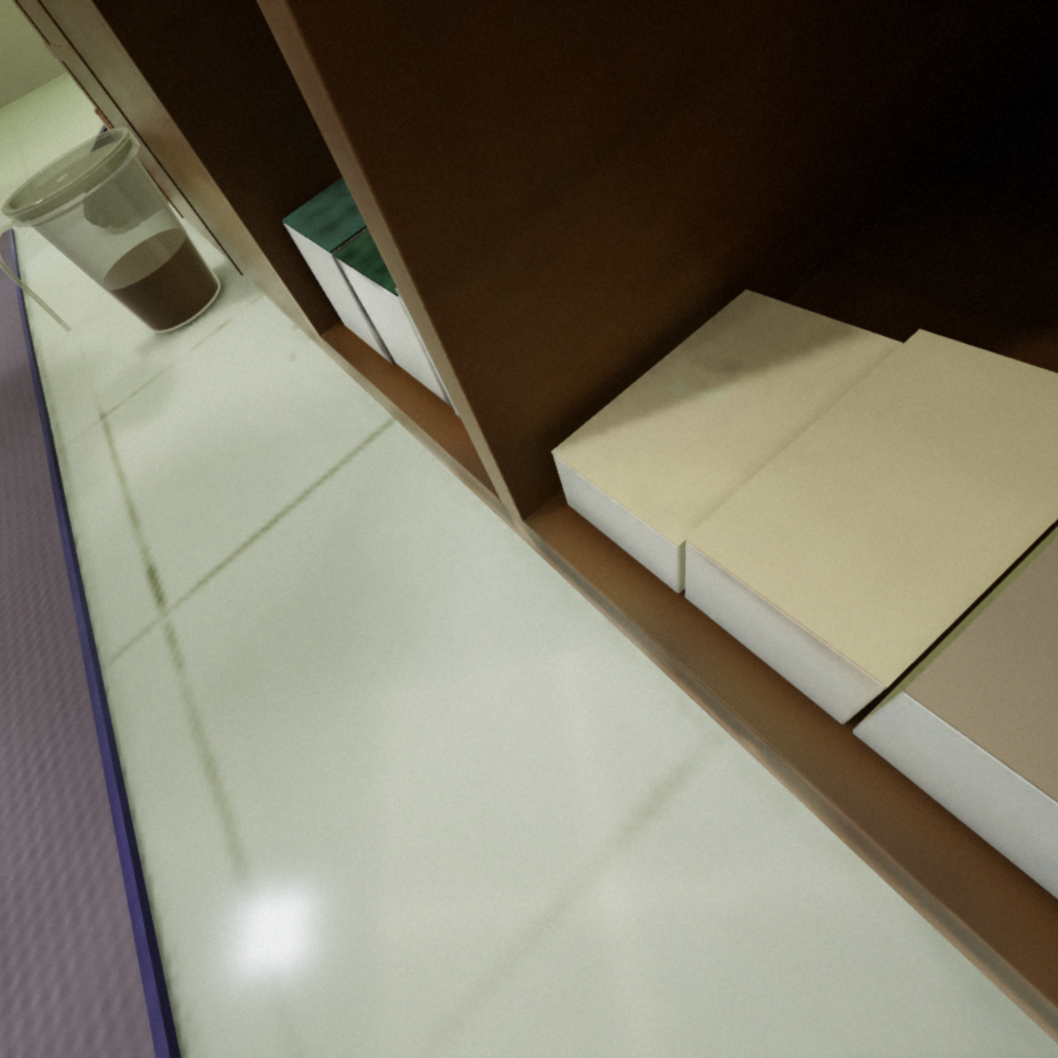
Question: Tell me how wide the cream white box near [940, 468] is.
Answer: 61 mm

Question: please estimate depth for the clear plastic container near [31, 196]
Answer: 444 mm

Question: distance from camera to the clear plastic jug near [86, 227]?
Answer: 416 mm

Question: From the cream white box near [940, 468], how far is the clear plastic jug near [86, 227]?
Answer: 564 mm

